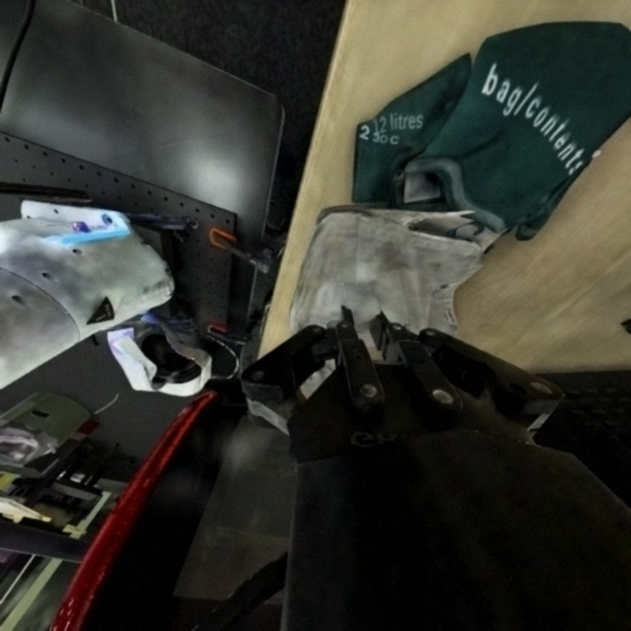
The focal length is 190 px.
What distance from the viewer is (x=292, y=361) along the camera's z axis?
0.096 metres

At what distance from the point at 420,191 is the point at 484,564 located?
0.207 meters

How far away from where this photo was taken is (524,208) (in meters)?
0.150

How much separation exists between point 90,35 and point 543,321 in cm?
68.5

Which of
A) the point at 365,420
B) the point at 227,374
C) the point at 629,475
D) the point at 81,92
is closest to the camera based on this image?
the point at 365,420

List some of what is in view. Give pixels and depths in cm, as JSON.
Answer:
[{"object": "dark green cloth", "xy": [482, 124], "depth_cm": 12.5}, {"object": "headset", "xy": [174, 357], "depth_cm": 49.4}]

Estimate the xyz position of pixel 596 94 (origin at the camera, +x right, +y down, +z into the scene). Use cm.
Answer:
(18.1, -14.2, 12.2)

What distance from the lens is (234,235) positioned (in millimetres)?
336

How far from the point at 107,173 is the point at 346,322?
1.456 feet

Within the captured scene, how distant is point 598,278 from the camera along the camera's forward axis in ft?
0.745

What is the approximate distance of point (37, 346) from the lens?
194mm

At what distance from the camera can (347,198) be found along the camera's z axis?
0.202 metres

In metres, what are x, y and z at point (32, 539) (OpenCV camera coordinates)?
(-0.526, 0.417, 0.353)

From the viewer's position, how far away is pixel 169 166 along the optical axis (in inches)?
11.58

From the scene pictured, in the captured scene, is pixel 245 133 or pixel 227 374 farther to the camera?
pixel 227 374

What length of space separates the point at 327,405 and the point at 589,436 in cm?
36.0

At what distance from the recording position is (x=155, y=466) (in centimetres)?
18.7

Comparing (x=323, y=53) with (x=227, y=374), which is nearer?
(x=227, y=374)
